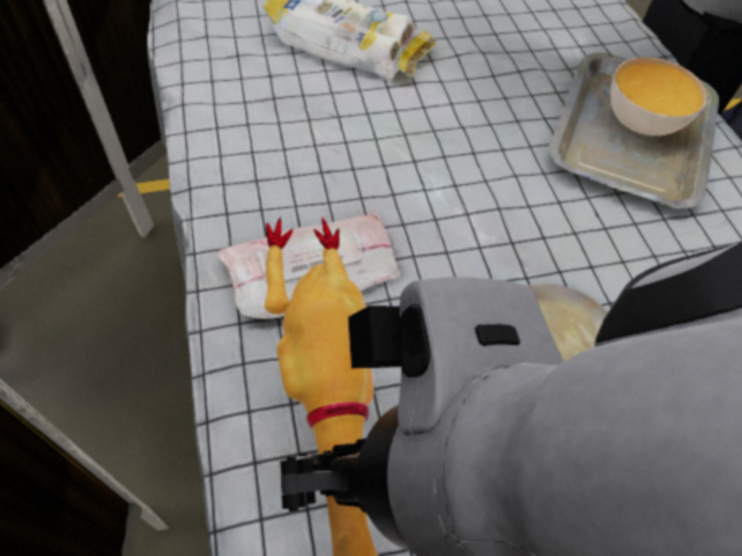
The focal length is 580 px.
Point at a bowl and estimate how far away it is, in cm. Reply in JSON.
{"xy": [619, 102], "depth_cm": 71.1}
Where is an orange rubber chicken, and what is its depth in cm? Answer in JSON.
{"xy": [315, 374], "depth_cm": 39.8}
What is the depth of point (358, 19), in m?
0.79
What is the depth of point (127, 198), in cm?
138.6
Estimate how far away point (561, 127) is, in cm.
72.3
